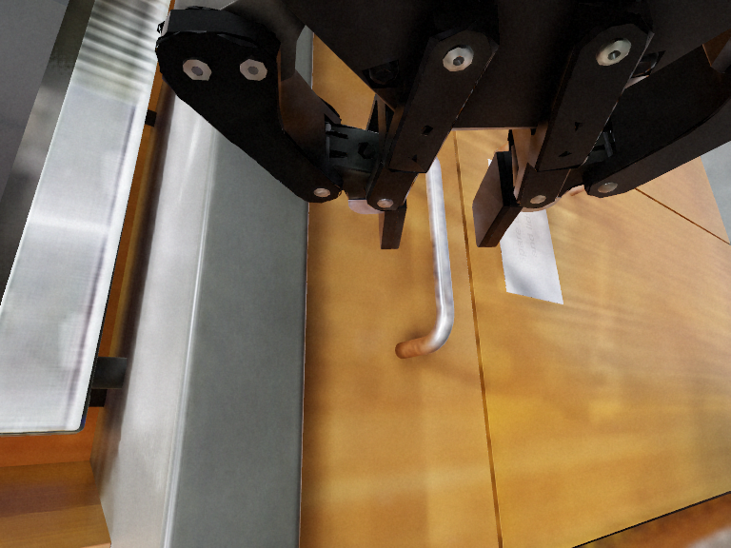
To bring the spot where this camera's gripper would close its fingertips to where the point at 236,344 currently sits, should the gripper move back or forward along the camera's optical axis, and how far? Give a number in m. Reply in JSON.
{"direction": "back", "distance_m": 0.043}

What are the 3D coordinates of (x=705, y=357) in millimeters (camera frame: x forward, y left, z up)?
(415, -352, -86)

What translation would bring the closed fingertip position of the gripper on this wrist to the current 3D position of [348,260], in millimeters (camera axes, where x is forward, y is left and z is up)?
(23, 37, -13)

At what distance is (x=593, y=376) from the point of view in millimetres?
283

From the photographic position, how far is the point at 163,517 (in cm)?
10.4

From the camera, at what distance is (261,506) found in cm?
11.6

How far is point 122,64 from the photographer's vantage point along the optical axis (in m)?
0.300

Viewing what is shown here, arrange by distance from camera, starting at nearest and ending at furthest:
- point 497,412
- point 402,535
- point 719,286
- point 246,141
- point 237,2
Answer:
1. point 237,2
2. point 246,141
3. point 402,535
4. point 497,412
5. point 719,286

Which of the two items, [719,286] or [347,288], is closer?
[347,288]

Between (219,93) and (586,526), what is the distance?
0.286m

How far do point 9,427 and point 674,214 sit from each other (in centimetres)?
64.6

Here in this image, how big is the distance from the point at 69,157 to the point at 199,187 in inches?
7.12

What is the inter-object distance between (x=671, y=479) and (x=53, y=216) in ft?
1.531

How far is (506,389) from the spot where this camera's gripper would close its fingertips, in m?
0.116

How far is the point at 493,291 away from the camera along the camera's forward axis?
0.810 feet

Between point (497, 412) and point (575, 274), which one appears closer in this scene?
point (497, 412)

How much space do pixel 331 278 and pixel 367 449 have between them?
0.075m

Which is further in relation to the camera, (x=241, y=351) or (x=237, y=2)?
(x=241, y=351)

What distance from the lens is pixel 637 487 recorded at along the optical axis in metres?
0.275

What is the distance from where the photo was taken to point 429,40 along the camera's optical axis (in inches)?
2.53

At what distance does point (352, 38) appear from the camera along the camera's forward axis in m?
0.071

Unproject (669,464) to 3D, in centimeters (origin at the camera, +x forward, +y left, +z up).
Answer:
(30.9, -23.4, -14.7)

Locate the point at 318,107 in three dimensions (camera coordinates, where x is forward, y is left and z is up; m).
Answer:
(0.111, 0.013, 0.046)

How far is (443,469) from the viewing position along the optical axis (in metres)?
0.188

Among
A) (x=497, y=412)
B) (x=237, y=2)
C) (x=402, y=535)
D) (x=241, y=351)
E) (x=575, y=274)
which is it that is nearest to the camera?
(x=237, y=2)

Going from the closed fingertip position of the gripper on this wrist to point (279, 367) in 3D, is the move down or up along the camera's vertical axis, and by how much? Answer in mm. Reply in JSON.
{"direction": "down", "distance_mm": 50}

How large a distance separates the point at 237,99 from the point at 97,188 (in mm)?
238
